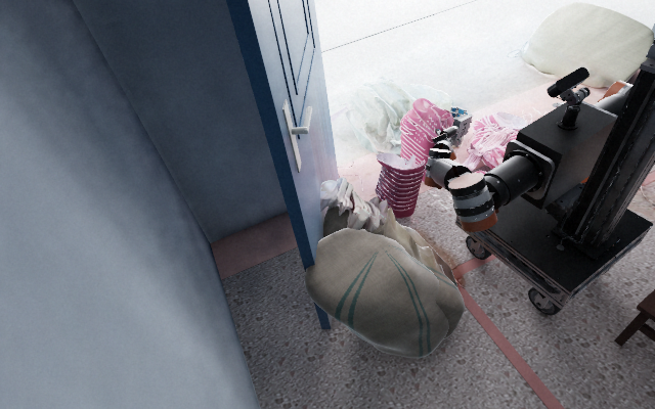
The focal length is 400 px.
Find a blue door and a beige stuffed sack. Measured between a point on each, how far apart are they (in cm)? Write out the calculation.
Blue door: pixel (288, 93), depth: about 112.9 cm
Beige stuffed sack: pixel (398, 319), depth: about 140.4 cm
Difference across the image: about 81.1 cm
Depth difference = 140.4 - 112.9 = 27.5 cm
Straight-line distance = sqrt(difference across the image^2 + depth difference^2) = sqrt(81.1^2 + 27.5^2) = 85.6 cm
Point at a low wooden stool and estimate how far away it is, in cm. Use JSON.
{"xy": [641, 320], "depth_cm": 150.3}
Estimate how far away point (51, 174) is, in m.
0.626
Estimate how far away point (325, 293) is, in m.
1.395
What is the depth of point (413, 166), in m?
2.157
